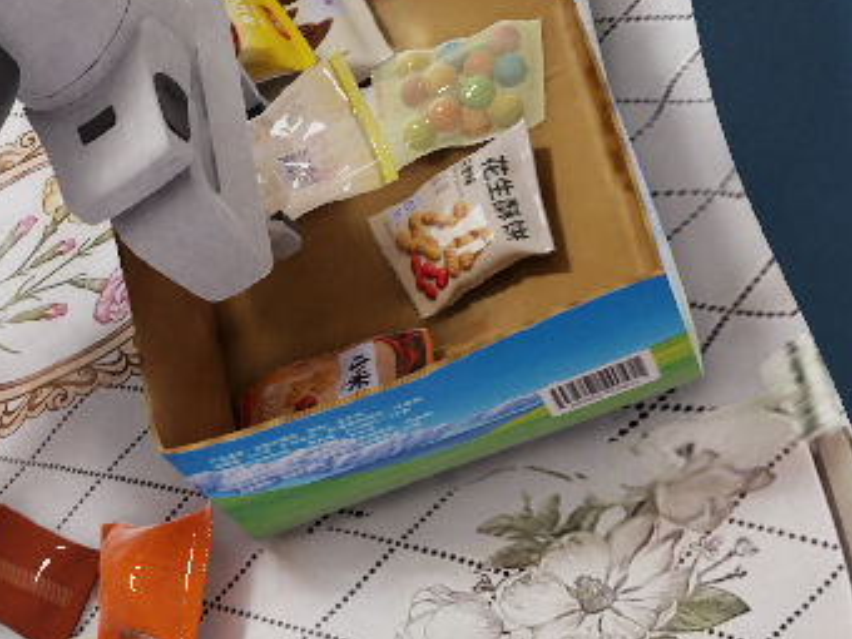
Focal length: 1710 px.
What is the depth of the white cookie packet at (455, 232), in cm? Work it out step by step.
Actual size ≈ 9.0 cm
Opposite edges: (393, 269), (538, 183)
Size in the image = √((538 − 393)² + (269 − 183)²) = 169 px
Depth = focal length × actual size ÷ size in the image = 1710 × 9.0 ÷ 169 = 91.1 cm
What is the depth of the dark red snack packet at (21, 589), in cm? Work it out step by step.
Actual size ≈ 5.9 cm
Opposite edges: (4, 626), (49, 529)
Size in the image = √((49 − 4)² + (626 − 529)²) = 107 px
Depth = focal length × actual size ÷ size in the image = 1710 × 5.9 ÷ 107 = 94.3 cm
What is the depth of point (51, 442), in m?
1.006
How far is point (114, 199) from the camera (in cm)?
77.7
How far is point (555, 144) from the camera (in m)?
0.916
